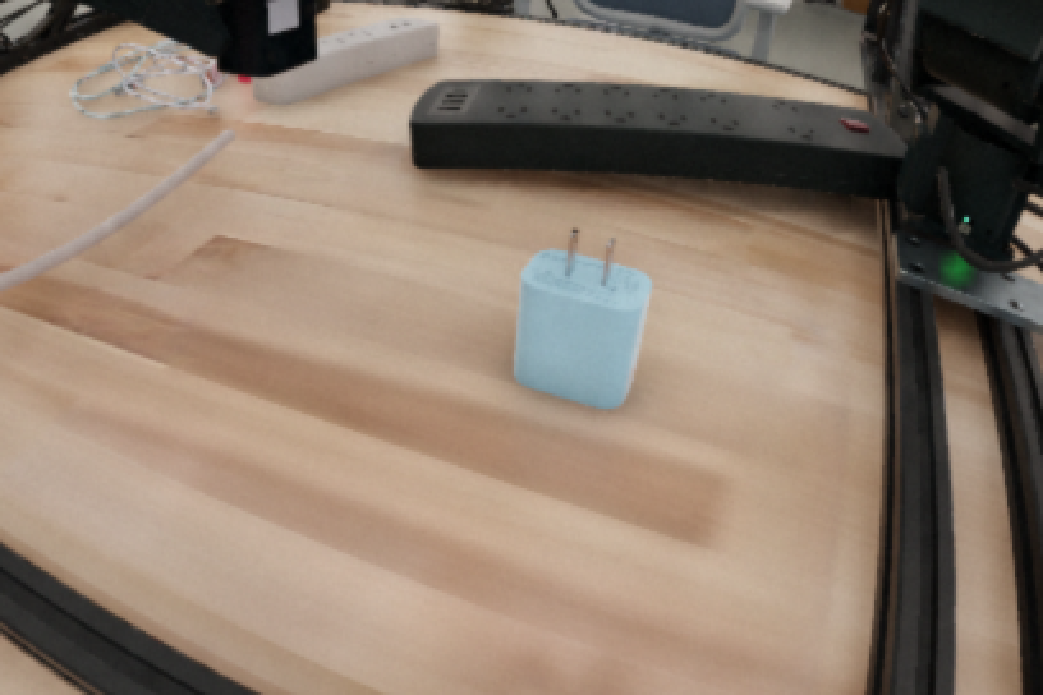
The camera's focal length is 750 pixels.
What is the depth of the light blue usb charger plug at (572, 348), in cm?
26.2
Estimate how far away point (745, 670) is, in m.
0.20
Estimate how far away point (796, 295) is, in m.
0.34
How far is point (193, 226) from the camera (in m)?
0.35
